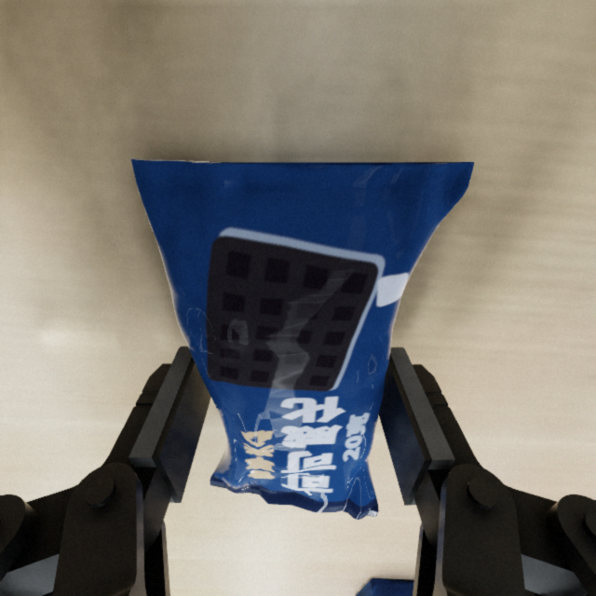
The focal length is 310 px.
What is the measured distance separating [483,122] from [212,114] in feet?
0.210

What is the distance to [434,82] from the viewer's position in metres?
0.068

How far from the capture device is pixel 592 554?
0.052 m

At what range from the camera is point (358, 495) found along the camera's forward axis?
0.106m

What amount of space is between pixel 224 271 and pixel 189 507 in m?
0.198

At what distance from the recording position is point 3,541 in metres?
0.053

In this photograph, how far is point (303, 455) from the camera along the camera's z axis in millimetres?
95

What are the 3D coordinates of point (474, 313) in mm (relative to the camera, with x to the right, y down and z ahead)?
(61, 5, 105)

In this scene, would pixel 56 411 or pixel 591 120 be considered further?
pixel 56 411

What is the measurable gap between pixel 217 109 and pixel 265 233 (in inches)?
1.37

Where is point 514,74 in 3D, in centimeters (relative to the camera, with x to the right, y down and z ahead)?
(4.8, -4.9, 6.7)

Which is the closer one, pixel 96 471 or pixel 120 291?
pixel 96 471

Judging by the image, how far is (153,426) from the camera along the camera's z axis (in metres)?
0.072

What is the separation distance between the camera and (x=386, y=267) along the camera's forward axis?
0.199 feet

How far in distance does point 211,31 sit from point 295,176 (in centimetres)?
3.6

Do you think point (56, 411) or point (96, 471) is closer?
point (96, 471)

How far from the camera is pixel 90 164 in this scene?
0.078 m
